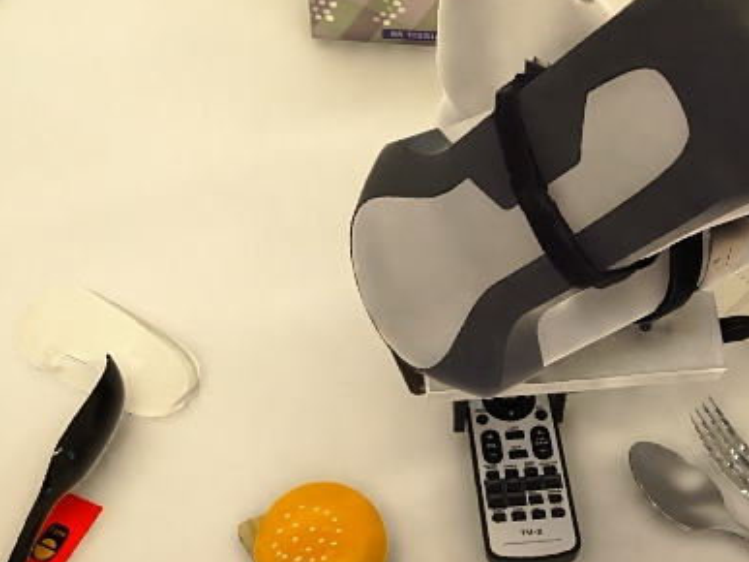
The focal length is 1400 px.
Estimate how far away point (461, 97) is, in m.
0.588
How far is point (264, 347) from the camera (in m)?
0.862
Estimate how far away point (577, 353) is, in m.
0.614
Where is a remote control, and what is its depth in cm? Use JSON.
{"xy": [515, 493], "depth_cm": 74.6}
